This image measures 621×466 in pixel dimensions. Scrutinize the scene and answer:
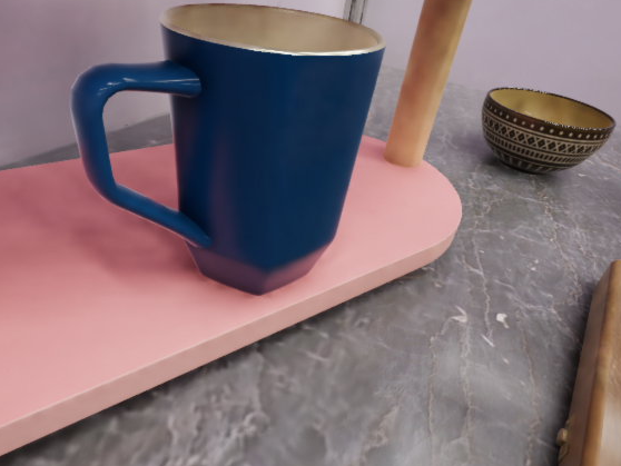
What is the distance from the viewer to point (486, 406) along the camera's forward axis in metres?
0.21

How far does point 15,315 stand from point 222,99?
0.13 metres

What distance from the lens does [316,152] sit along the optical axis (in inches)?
6.00

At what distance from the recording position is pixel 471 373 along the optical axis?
0.22 metres

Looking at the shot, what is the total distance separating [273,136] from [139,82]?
0.146ft

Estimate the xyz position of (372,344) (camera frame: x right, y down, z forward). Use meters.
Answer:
(0.031, 0.057, 0.227)

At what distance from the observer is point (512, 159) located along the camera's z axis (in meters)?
0.41

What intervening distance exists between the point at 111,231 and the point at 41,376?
0.09 meters

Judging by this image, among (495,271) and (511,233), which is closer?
(495,271)

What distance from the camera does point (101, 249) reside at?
0.685ft

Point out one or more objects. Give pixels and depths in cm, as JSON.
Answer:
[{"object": "patterned bowl", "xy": [561, 134], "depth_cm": 37.4}, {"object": "dark blue mug", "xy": [264, 119], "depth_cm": 13.7}]

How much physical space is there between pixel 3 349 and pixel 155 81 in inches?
4.65

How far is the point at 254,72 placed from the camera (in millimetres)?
127

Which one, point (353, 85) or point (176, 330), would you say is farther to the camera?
point (176, 330)

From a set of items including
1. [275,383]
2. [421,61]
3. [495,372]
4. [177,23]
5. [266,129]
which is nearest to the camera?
[266,129]

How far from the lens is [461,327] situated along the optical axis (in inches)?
9.71

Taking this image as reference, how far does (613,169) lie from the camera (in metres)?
0.47

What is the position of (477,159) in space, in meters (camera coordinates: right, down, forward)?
(0.167, -0.075, 0.441)
